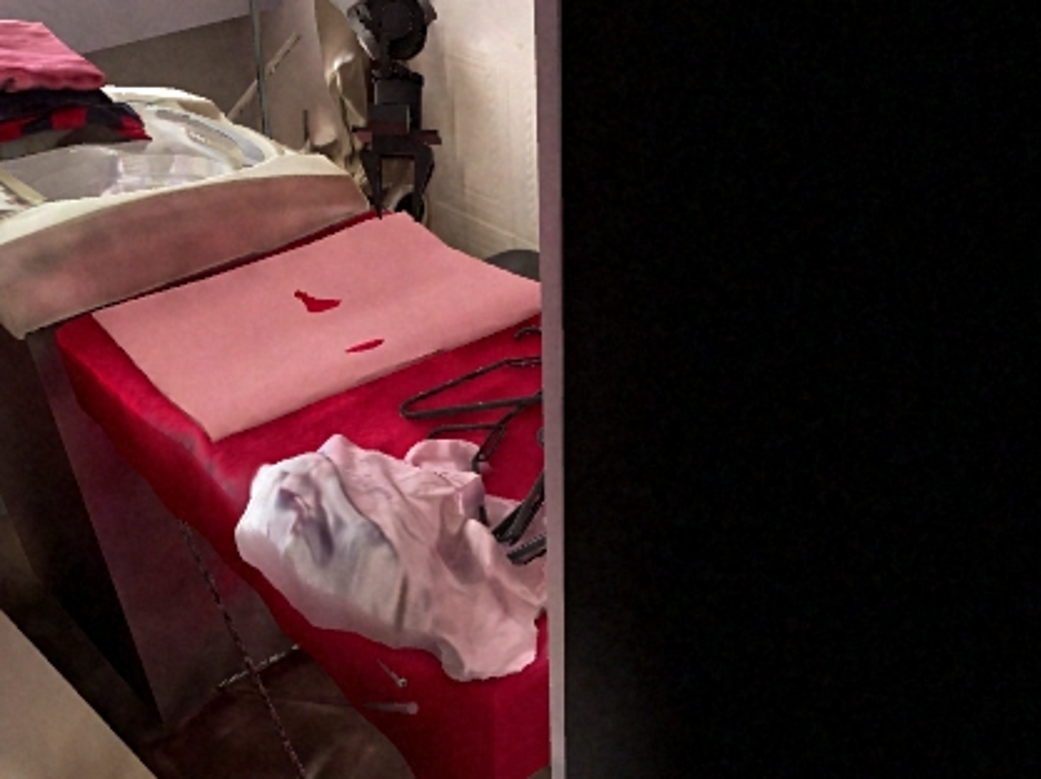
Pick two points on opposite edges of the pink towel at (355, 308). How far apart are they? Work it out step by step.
True span ≈ 48.8 cm
Edges: (147, 378), (487, 264)
Span in pixels = √((487 − 147)² + (378 − 264)²) = 359 px
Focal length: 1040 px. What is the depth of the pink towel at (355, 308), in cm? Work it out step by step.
Depth = focal length × true span / span in pixels = 1040 × 48.8 / 359 = 141.4 cm
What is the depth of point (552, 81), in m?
0.46
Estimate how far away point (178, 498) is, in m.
1.28
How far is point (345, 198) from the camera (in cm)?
162.8
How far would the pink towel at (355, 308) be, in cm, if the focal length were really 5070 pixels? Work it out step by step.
Depth = focal length × true span / span in pixels = 5070 × 48.8 / 359 = 689.2 cm
